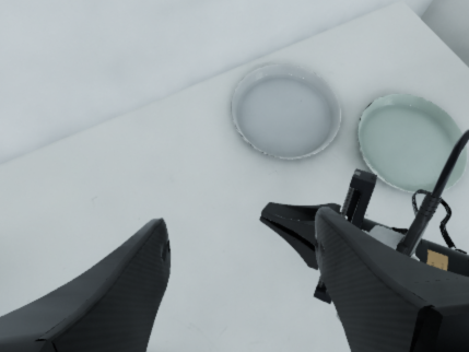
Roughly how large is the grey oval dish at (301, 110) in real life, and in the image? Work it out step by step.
True size: about 18.7 cm
Opposite edges: (230, 110), (341, 110)
Size in pixels = 341 - 230 = 111 px
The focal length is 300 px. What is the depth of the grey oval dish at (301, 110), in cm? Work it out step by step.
Depth = focal length * true size / size in pixels = 300 * 18.7 / 111 = 50.5 cm
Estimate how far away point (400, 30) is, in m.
0.62
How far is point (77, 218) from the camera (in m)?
0.43
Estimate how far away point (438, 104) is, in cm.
55.4
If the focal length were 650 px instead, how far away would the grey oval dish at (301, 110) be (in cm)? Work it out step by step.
Depth = focal length * true size / size in pixels = 650 * 18.7 / 111 = 109.5 cm
